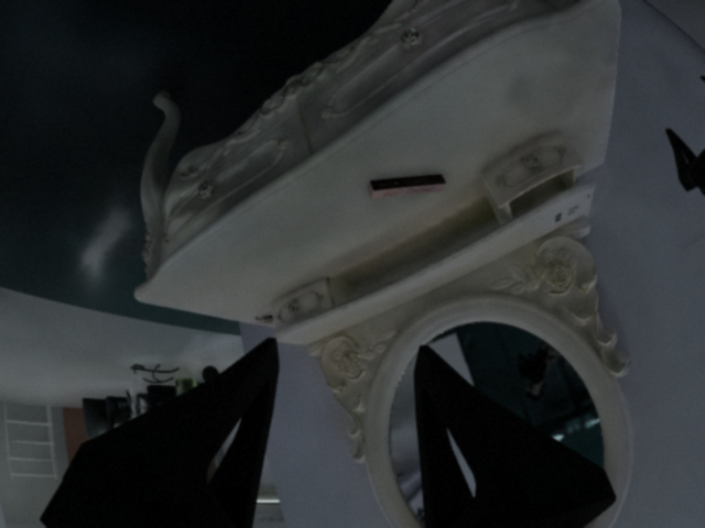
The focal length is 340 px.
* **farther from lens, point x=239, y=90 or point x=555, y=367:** Point x=239, y=90.
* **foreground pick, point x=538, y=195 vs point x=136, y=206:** Point x=538, y=195.
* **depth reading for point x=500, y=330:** 65.7cm.
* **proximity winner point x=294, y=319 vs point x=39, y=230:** Point x=294, y=319.
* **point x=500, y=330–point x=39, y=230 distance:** 199.6cm.
